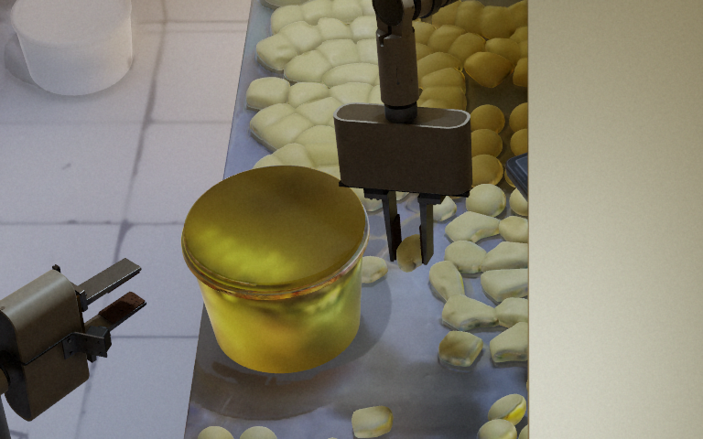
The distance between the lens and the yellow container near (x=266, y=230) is 2.6 m.
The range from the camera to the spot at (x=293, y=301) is 2.6 m.
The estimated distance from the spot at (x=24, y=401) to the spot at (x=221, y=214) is 0.4 m.
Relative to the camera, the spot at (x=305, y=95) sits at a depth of 3.0 m.
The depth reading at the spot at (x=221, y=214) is 2.6 m.
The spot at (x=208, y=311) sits 2.7 m from the camera.
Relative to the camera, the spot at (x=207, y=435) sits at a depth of 2.5 m.
